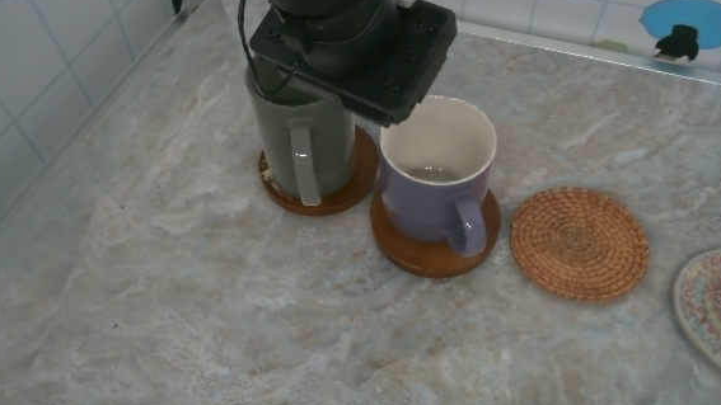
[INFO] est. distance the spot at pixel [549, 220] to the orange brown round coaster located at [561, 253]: 3.2 centimetres
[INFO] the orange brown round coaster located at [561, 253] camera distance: 48.5 centimetres
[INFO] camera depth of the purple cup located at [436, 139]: 49.8 centimetres
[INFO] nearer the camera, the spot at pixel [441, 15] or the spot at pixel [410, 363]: the spot at pixel [441, 15]
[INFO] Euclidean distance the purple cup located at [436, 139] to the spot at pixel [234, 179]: 18.8 centimetres
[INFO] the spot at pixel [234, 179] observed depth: 54.9 centimetres
